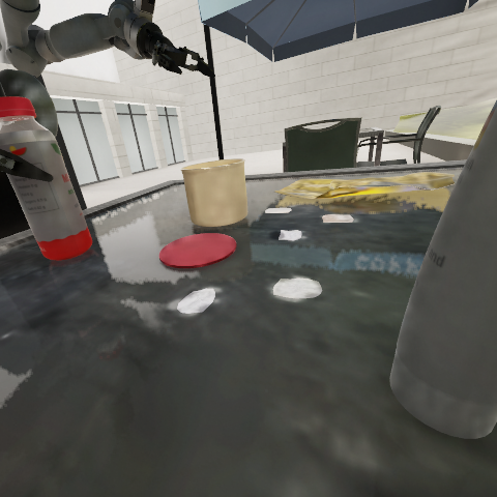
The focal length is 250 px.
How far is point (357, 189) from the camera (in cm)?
37.5
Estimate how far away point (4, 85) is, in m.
0.47
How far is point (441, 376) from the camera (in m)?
0.09
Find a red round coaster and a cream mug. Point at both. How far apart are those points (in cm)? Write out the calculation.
Red round coaster: at (199, 246), depth ≈ 28.7 cm
Cream mug: at (208, 191), depth ≈ 32.5 cm
Gap across the image ≈ 7.5 cm
Depth gap = 32.5 − 28.7 = 3.8 cm
Distance = √(gap across the image² + depth gap²) = √(7.5² + 3.8²) = 8.4 cm
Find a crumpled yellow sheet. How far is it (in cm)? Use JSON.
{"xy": [436, 180], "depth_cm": 36.0}
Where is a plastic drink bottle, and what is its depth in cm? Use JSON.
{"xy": [49, 217], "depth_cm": 28.5}
